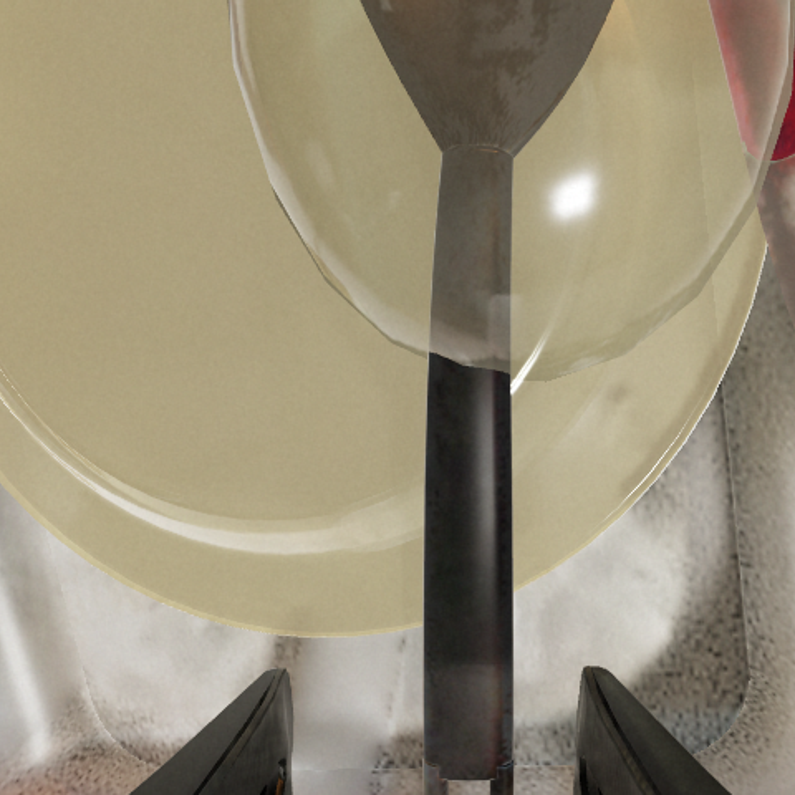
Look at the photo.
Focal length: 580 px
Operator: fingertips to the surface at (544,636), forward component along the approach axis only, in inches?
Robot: 2.4 in
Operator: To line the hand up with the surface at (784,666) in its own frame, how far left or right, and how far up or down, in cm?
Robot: right: 9.0 cm, down: 4.1 cm
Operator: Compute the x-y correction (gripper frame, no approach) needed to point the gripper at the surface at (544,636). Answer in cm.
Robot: right: 2.9 cm, down: 4.2 cm
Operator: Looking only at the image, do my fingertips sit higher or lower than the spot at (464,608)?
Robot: lower
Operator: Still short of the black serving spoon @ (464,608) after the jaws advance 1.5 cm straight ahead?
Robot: yes
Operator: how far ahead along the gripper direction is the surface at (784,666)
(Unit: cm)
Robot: 4.7 cm
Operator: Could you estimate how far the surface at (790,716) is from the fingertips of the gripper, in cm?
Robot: 11.6 cm
